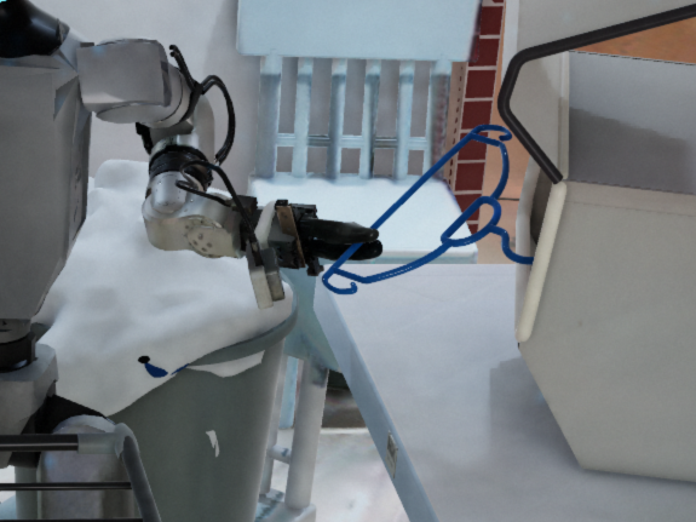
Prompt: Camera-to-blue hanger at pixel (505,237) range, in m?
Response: I'd estimate 3.39 meters.

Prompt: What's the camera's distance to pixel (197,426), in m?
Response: Close to 3.95 meters.

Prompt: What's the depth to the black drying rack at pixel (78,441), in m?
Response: Maybe 3.13 meters.

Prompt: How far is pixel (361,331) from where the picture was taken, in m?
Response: Somewhere near 3.65 meters.

